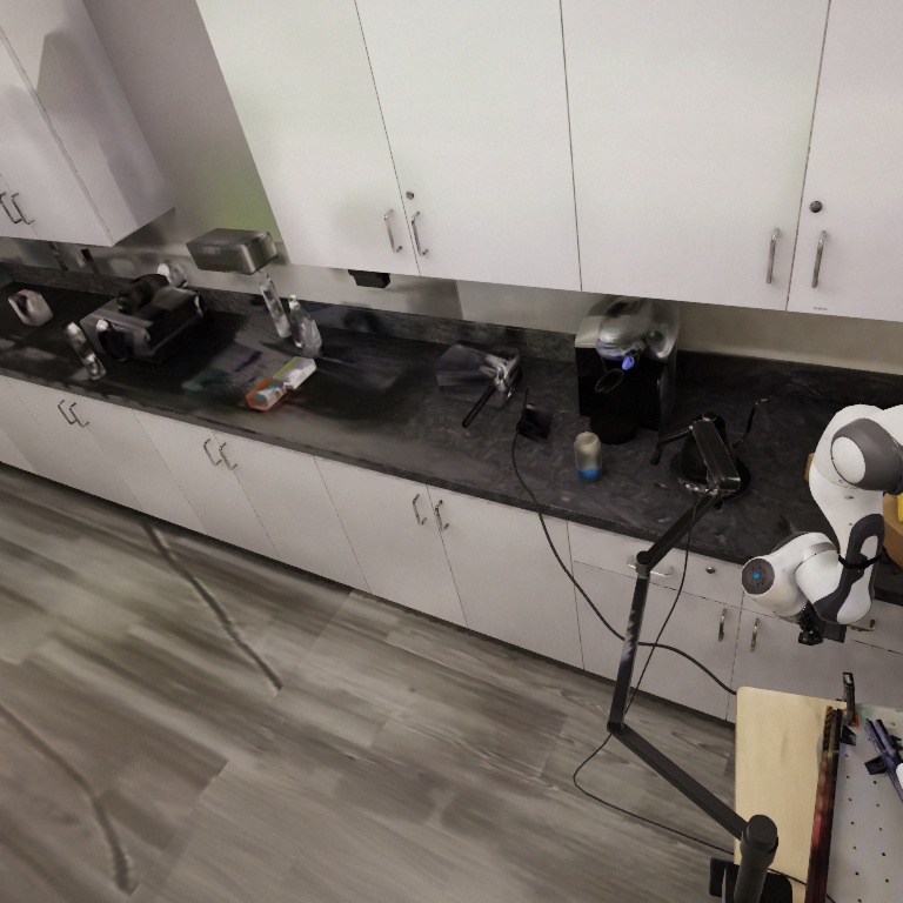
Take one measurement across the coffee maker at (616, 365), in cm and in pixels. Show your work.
True size: about 26.2 cm
Edge pixels: (576, 363), (675, 369)
Size in the image = sqrt((675 - 576)^2 + (369 - 363)^2) = 99 px
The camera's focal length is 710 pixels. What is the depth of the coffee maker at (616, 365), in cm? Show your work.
Depth = focal length * true size / size in the image = 710 * 26.2 / 99 = 187.9 cm
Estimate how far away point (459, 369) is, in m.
2.130
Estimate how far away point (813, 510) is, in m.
1.654
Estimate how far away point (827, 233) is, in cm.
135.0
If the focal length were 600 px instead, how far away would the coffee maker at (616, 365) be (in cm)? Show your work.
Depth = focal length * true size / size in the image = 600 * 26.2 / 99 = 158.8 cm
